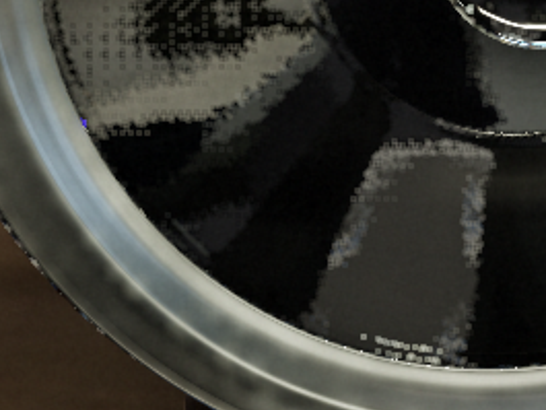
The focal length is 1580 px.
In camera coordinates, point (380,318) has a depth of 14.0 centimeters.
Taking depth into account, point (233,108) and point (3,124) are 1.9 centimeters apart.
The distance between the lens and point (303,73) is 13.1 centimeters.
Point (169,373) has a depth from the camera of 13.7 centimeters.
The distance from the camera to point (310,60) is 13.0 centimeters.
